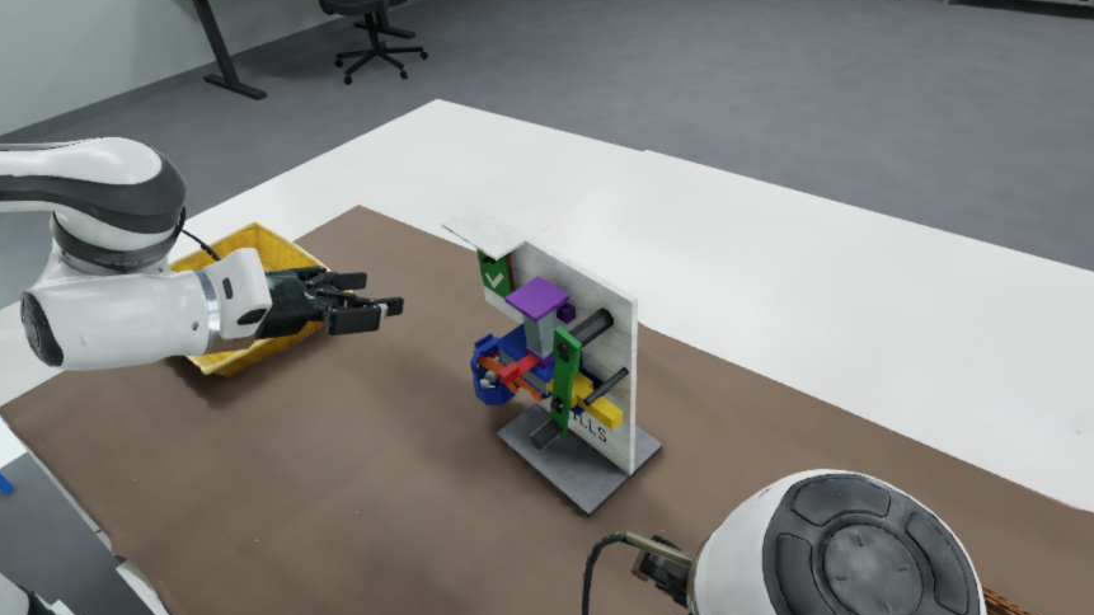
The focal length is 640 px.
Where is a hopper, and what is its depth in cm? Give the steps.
Location: (539, 301)
Opposite edges: (530, 369), (538, 276)
Span in pixels = sqrt((538 - 530)^2 + (369 - 276)^2) = 93 px
Actual span: about 12.0 cm
Depth = focal length * actual span / span in pixels = 640 * 12.0 / 93 = 82.6 cm
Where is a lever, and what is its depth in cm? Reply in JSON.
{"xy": [552, 427], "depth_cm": 83.0}
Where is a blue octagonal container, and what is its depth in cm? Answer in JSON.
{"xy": [489, 395], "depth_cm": 97.9}
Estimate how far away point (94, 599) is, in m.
1.60
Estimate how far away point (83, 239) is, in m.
0.58
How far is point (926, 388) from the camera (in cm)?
102.8
